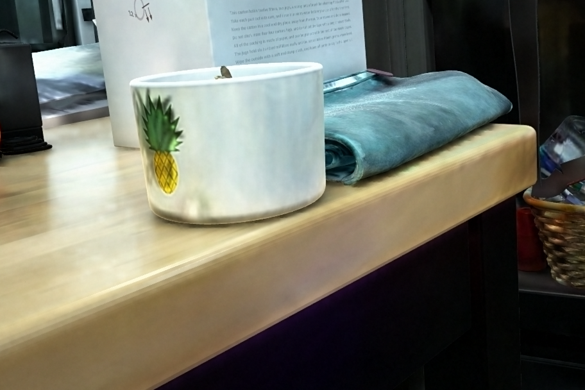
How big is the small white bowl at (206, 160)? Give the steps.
True size ~ 7.4 cm
Edge pixels: (141, 152), (324, 136)
Size in pixels = sqrt((324 - 141)**2 + (152 - 136)**2) = 184 px
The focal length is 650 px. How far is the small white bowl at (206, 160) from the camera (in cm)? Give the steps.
Depth = focal length * true size / size in pixels = 650 * 7.4 / 184 = 26.1 cm
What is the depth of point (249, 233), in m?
0.240
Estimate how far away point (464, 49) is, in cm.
97.2
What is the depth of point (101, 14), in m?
0.434
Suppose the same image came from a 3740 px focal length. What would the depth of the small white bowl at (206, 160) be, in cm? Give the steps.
Depth = focal length * true size / size in pixels = 3740 * 7.4 / 184 = 150.4 cm
